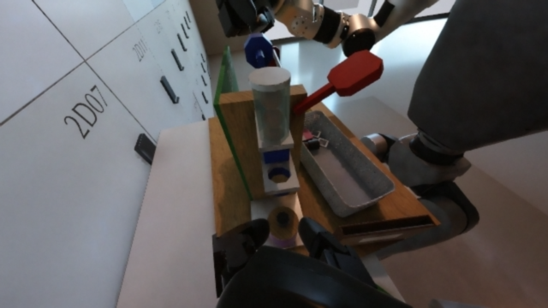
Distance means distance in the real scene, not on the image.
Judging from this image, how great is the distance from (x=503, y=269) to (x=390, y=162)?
3.564ft

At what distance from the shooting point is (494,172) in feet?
3.868

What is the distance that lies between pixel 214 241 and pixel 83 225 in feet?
0.858

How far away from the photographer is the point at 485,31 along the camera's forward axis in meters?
0.212

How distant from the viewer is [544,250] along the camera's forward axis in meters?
0.860

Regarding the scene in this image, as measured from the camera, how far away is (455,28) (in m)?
0.245

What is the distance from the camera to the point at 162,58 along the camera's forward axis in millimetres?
710

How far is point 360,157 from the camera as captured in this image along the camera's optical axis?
319mm

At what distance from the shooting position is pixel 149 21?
679mm

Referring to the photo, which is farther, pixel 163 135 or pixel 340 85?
pixel 163 135

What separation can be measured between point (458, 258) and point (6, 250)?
1.516 metres

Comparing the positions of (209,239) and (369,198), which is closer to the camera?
(209,239)

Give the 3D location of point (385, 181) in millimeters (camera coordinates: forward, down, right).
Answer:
(278, 49, 196)

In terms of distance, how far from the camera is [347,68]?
14.2cm

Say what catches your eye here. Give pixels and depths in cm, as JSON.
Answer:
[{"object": "grey basket", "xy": [338, 174], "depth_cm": 34.7}, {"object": "dark brown box", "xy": [388, 233], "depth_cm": 21.6}]

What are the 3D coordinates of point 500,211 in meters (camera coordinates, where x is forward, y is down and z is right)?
(0.999, 0.364, 1.426)

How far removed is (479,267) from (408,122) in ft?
3.972

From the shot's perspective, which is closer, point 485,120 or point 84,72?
point 485,120
